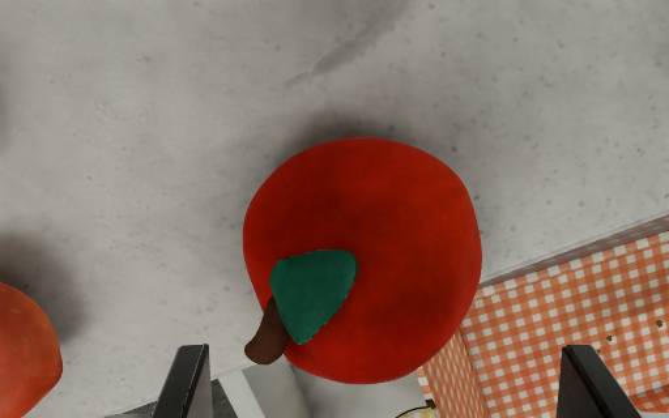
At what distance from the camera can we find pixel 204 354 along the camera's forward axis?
172 mm

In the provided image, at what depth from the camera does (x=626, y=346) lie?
18.39 inches

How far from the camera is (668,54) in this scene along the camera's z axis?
0.26 m

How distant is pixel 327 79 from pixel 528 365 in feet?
0.92

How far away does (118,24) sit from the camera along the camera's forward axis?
0.842 ft

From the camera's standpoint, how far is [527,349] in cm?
46.5

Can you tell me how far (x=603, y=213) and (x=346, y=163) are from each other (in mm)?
116

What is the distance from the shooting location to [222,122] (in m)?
0.27

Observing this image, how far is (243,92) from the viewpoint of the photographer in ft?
0.87

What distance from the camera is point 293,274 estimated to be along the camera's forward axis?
218 millimetres

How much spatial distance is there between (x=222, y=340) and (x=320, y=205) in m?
0.10

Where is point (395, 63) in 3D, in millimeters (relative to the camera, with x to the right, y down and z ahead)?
(22, -52, 263)

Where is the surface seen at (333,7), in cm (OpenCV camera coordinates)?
(0.0, -7.0, 25.7)

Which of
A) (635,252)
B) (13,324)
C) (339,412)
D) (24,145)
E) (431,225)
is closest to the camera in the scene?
(431,225)

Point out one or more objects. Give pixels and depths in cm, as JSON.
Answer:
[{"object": "red plush toy", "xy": [362, 234], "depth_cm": 20.8}]

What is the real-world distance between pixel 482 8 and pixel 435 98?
35mm

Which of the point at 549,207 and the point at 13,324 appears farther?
the point at 549,207

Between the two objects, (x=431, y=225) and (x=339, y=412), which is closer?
(x=431, y=225)
